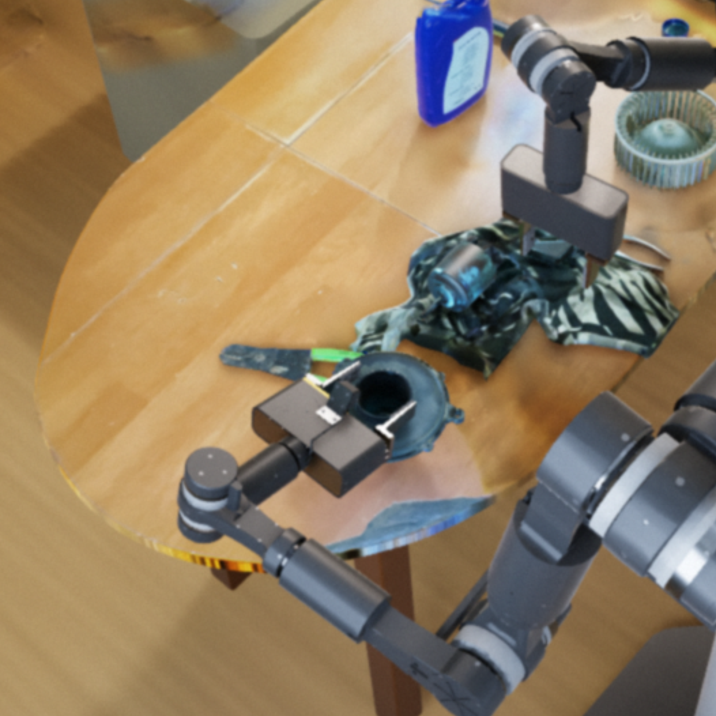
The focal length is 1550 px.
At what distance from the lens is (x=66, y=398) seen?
6.575 ft

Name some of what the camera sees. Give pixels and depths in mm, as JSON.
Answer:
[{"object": "grey motor", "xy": [445, 281], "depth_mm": 1977}, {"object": "green handled wire stripper", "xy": [296, 365], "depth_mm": 1998}, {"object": "blue oil bottle", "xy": [451, 75], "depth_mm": 2166}, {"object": "grey blower wheel", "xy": [663, 142], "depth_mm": 2133}]

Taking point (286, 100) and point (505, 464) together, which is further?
point (286, 100)

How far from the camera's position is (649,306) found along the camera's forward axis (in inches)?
79.40

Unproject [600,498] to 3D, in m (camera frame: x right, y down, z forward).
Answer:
(0.195, 0.113, 1.251)

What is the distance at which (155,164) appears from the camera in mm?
2236

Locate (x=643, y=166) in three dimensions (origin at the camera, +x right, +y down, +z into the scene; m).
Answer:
(0.397, -0.266, 2.155)

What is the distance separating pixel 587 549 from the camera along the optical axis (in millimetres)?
1363

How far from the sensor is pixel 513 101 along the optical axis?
2262mm

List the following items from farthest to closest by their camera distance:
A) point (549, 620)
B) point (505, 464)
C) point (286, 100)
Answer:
point (286, 100) → point (505, 464) → point (549, 620)

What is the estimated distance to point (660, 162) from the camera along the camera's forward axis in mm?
2092

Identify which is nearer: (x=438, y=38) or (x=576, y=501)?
(x=576, y=501)

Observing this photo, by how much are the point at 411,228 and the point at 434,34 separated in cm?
26.4

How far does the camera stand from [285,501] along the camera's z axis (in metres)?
1.89

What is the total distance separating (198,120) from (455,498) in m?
0.75

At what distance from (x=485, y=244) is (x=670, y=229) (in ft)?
0.89

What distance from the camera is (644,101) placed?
217.2 cm

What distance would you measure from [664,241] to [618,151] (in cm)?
16.0
